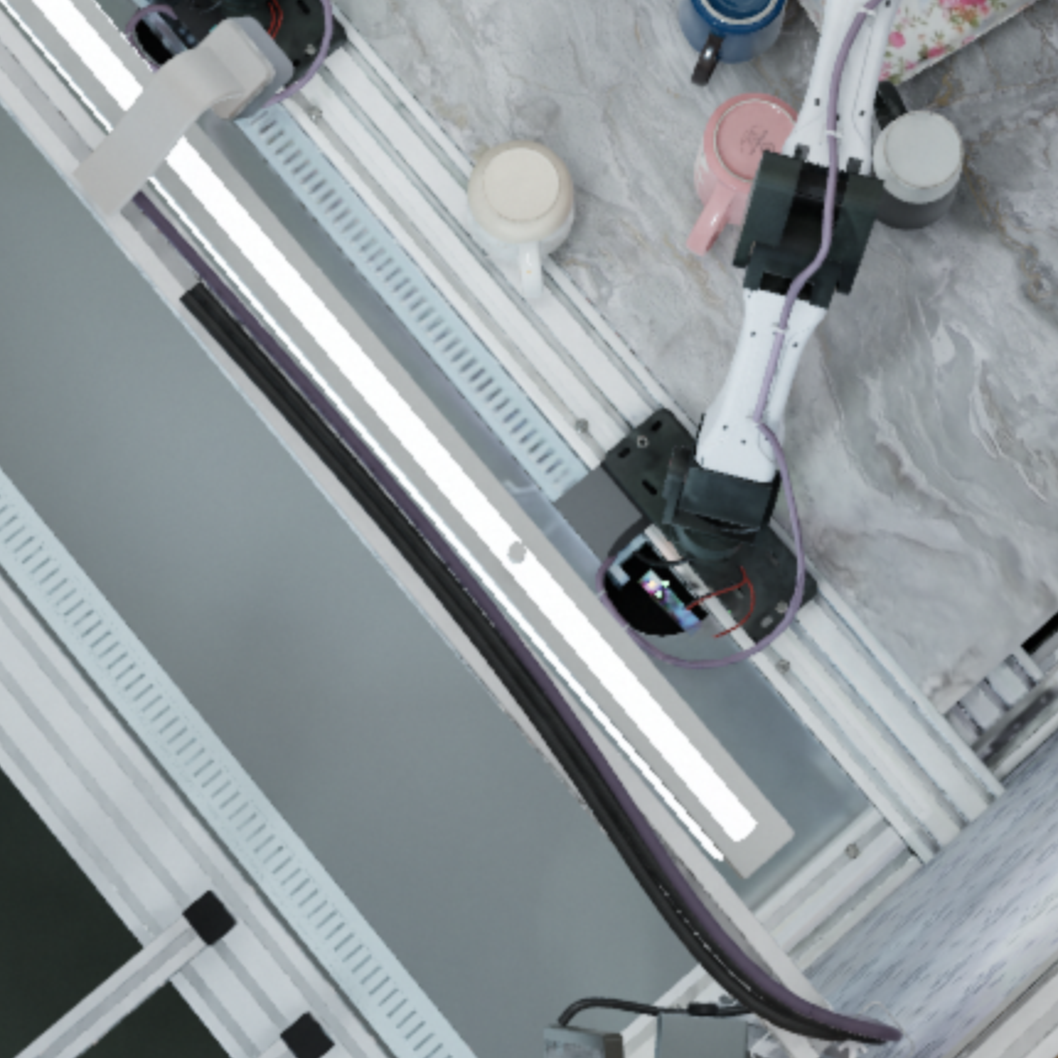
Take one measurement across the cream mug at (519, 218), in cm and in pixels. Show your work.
Actual span ~ 8.6 cm
Endpoints: (467, 218), (573, 218)
Span in the image = 573 - 467 = 106 px
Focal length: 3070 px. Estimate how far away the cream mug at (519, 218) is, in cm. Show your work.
Depth = focal length * actual span / span in the image = 3070 * 8.6 / 106 = 249.1 cm
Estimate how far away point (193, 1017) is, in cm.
311.3
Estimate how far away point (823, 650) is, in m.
2.505
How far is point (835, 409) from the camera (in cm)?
255.6
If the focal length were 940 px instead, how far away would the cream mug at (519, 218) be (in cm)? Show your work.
Depth = focal length * actual span / span in the image = 940 * 8.6 / 106 = 76.3 cm
